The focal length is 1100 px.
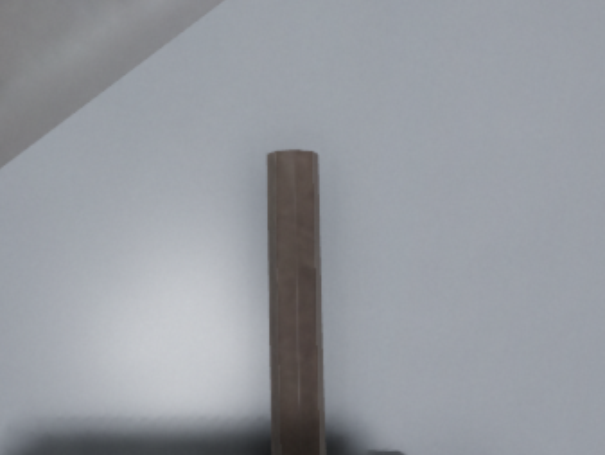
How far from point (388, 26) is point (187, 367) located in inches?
2.21

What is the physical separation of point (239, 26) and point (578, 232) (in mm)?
56

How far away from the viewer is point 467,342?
0.507ft

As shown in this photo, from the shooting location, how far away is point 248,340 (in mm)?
151

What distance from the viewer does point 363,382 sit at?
152 mm

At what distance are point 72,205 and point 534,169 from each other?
0.214ft

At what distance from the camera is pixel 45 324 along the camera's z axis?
0.148 metres

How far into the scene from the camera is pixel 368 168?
0.512ft

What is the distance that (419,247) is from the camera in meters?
0.155

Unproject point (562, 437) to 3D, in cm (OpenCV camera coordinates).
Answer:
(3.6, 2.9, 15.4)

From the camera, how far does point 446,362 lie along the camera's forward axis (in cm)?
15.4

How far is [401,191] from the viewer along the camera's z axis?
0.156m

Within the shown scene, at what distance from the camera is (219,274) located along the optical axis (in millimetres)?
152

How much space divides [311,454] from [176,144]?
4.6 cm

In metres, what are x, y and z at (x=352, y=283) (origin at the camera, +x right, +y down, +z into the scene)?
(0.007, 0.008, 0.154)

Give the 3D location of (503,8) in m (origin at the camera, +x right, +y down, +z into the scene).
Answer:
(0.029, -0.032, 0.161)

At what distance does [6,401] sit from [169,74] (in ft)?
0.164

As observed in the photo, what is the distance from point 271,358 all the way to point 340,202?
0.080ft
